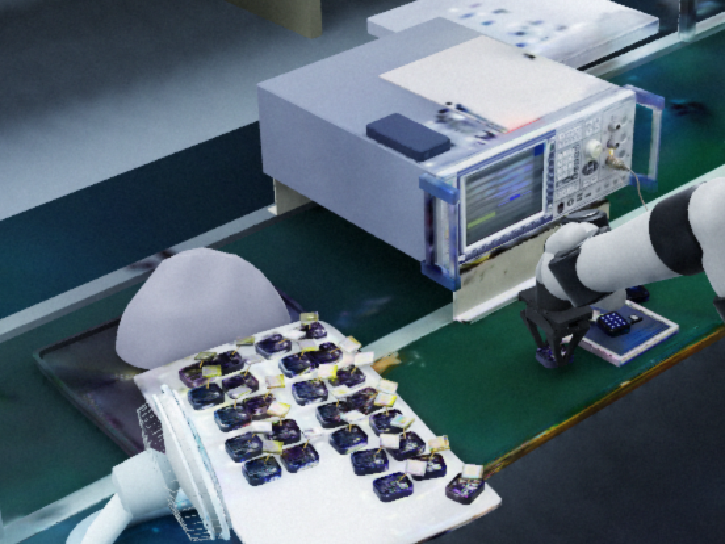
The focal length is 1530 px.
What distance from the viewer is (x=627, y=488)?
10.567 feet

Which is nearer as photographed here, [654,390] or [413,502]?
[413,502]

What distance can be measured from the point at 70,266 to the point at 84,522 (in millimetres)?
714

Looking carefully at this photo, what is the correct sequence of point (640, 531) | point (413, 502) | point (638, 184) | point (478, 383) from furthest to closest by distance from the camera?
point (640, 531), point (638, 184), point (478, 383), point (413, 502)

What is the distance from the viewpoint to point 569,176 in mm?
2449

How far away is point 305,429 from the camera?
84.88 inches

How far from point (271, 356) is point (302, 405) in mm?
116

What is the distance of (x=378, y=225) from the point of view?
2429mm

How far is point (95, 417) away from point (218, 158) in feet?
2.788

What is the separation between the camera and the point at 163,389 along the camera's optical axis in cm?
191.6

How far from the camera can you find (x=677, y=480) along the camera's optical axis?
3.238 m

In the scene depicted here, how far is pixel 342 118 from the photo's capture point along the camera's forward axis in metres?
2.432

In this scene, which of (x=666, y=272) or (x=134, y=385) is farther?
(x=134, y=385)

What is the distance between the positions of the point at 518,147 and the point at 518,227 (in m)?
0.140

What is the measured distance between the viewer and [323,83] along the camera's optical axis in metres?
2.551

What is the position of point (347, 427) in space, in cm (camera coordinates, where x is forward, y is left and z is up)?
(217.0, 2.2, -21.9)

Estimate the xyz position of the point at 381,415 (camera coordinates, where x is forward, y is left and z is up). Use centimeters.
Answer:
(219.1, -2.7, -20.4)

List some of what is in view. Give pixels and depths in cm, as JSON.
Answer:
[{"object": "white desk fan", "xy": [181, 484], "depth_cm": 191.1}, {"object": "gray measuring instrument", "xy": [456, 187], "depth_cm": 228.5}, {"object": "dark electronic module", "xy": [360, 460], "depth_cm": 211.1}]
